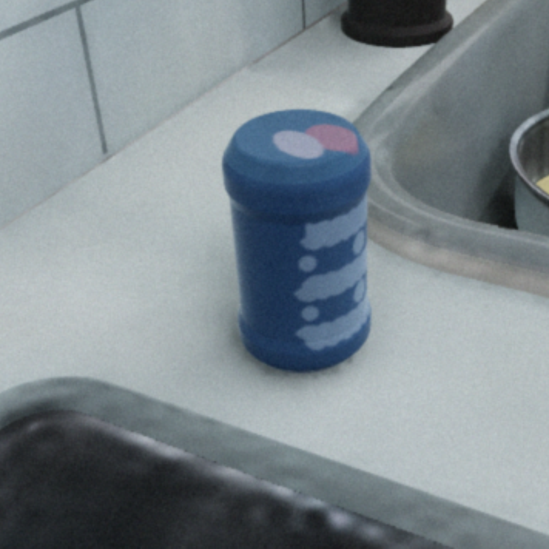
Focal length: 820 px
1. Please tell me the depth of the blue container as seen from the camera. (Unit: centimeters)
That's 11.7 cm.
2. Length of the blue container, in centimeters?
4.0 cm or so.
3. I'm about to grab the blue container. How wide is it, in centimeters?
It measures about 2.0 cm.
